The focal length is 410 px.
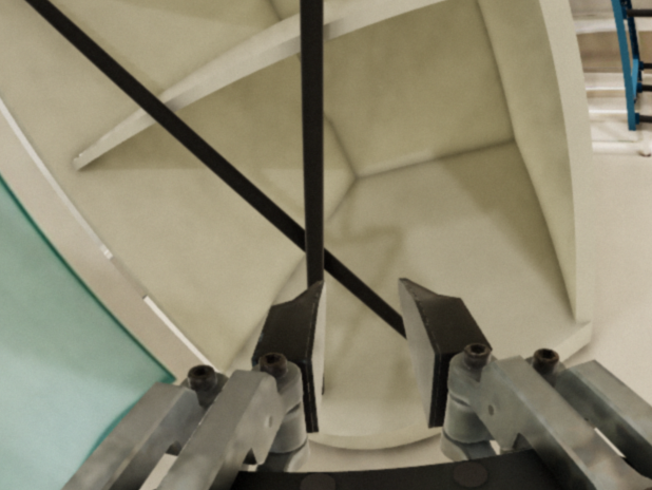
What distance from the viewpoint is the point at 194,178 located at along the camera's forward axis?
360 mm

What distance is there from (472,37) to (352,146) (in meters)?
0.217

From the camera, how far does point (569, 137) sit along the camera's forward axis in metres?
0.178

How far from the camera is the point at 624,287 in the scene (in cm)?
29.5

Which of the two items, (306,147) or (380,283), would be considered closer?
(306,147)

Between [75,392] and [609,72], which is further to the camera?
[609,72]

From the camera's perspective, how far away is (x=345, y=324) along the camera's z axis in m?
0.370

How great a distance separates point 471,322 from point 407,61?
17.27 inches

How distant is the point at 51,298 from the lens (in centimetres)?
28.6

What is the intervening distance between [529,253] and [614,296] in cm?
9.0

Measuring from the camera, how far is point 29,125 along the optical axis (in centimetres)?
23.3

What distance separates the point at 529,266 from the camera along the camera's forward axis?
32.4 cm

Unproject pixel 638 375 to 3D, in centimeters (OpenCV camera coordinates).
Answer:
(23.6, 9.9, 23.5)

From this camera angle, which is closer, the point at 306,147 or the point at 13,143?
the point at 306,147

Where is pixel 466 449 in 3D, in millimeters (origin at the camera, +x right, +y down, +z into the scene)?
(28, 40, 70)

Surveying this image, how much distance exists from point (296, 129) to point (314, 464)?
0.364 m

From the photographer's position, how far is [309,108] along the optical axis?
0.598ft
